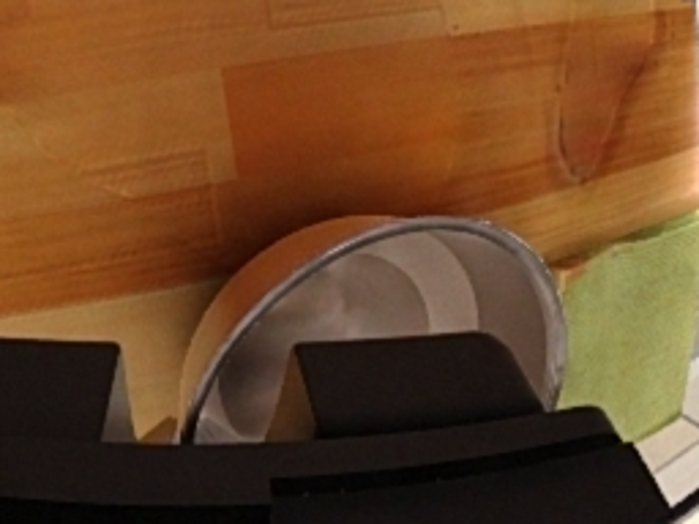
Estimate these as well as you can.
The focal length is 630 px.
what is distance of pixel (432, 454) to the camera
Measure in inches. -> 1.7 inches
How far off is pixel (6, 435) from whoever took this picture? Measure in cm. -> 3.7 centimeters
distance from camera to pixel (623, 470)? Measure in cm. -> 4.4 centimeters
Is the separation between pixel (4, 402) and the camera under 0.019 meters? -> nope
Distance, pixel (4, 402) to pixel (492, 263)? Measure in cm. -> 15.8 centimeters
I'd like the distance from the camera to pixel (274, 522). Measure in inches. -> 1.5 inches
